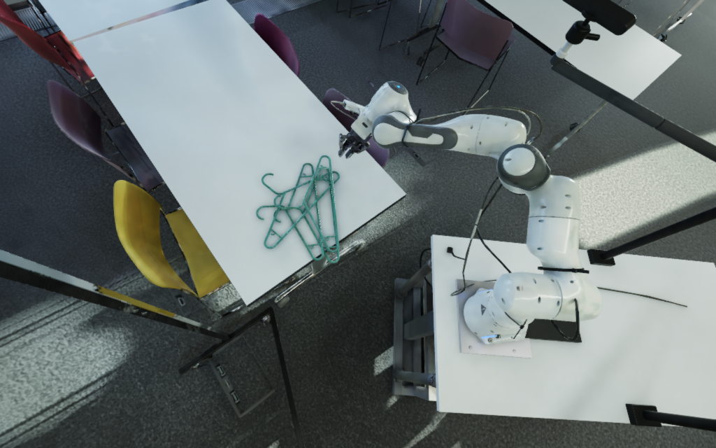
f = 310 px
Where along the depth axis is the point at x=450, y=82, counting from the camera (feet)? Tell me briefly.
The camera is 8.8 ft from the point at x=450, y=82.

Can you tell how far the clothes rack at x=12, y=262 is from the camera (feet)? Tell me briefly.
Looks like 1.4 ft.

Along the viewing direction, how far away is the yellow chair at x=127, y=201 (feet)? Tell me briefly.
3.9 ft or so.

What distance separates the point at x=352, y=208 from the camera (feet)? Tell me briefly.
It's roughly 4.1 ft from the lens.

How far is the point at x=476, y=96 from where the picture was taken (feet)? Tell me briefly.
It's roughly 8.7 ft from the lens.

Find the distance between the clothes rack at x=12, y=262 and the point at x=476, y=96. Answer in feet. Tell me briefly.
I get 9.6 ft.

